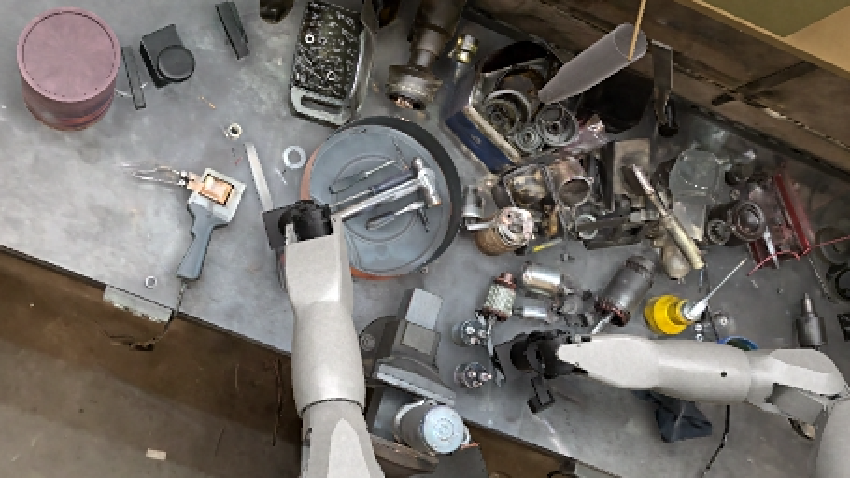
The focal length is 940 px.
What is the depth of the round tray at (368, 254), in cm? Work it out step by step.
Actual size ≈ 32.3 cm
Opposite edges: (341, 127), (433, 262)
Apparent size = √((433 − 341)² + (262 − 127)²) = 163 px
Distance = focal length × actual size / apparent size = 940 × 32.3 / 163 = 186.3 cm
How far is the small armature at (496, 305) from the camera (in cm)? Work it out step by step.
Actual size ≈ 15.4 cm
Opposite edges: (483, 347), (508, 272)
Apparent size = √((508 − 483)² + (347 − 272)²) = 79 px
Distance = focal length × actual size / apparent size = 940 × 15.4 / 79 = 183.2 cm
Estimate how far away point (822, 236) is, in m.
2.084
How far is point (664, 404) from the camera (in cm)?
186.3
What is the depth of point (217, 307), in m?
1.745
